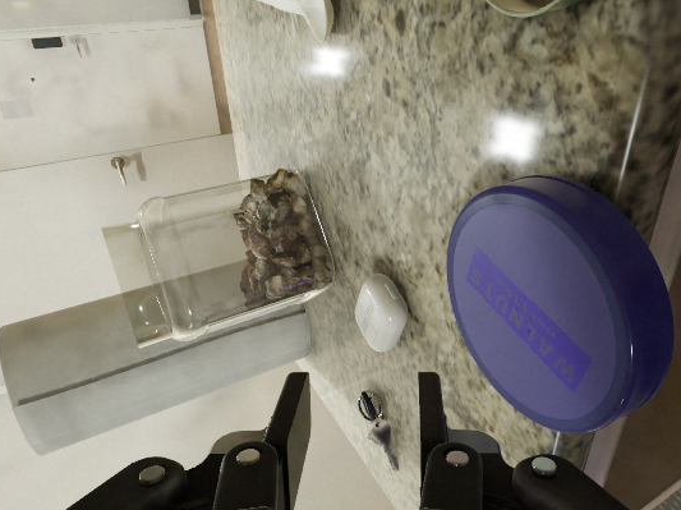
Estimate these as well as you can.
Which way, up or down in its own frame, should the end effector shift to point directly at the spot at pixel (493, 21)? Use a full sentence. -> In the gripper's own frame, pointing straight at the spot at pixel (493, 21) requires the gripper to move up.
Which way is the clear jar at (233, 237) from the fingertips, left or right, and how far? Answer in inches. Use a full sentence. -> Measured sideways from the fingers, the position of the clear jar at (233, 237) is 4.9in to the left.
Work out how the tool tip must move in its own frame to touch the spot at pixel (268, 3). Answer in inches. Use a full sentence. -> The hand-frame displacement from the fingertips to the spot at pixel (268, 3) is 3.7in to the left, 6.7in up and 12.8in forward.
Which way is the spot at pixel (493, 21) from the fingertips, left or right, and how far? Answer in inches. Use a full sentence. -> Measured sideways from the fingers, the position of the spot at pixel (493, 21) is 2.1in to the right.
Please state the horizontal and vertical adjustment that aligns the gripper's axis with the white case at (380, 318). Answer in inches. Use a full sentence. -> The sideways and vertical offset from the gripper's axis to the white case at (380, 318) is 0.1in to the left and 2.1in down.
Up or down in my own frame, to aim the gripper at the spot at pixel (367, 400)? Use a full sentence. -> In the tool frame, the vertical direction toward the spot at pixel (367, 400) is down.
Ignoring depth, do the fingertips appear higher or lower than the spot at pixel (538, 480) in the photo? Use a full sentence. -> The fingertips are higher in the photo.
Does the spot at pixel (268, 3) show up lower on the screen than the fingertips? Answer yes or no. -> No.
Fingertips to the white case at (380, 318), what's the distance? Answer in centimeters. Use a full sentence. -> Measured at the fingertips, my distance to the white case at (380, 318) is 21.0cm.
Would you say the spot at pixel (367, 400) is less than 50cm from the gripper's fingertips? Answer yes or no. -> yes
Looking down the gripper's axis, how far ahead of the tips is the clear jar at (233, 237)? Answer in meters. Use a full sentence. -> The gripper's remaining advance to be level with the clear jar at (233, 237) is 0.282m.
